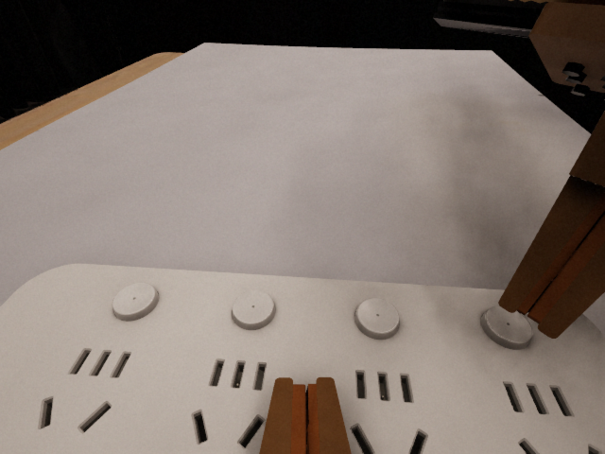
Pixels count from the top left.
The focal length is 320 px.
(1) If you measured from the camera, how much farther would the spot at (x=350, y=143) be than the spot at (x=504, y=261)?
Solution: 107 mm.
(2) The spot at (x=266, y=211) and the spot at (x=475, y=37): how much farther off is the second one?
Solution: 1063 mm.
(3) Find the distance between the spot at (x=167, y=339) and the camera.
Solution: 102 mm.
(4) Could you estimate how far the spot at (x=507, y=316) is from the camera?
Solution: 107 mm.
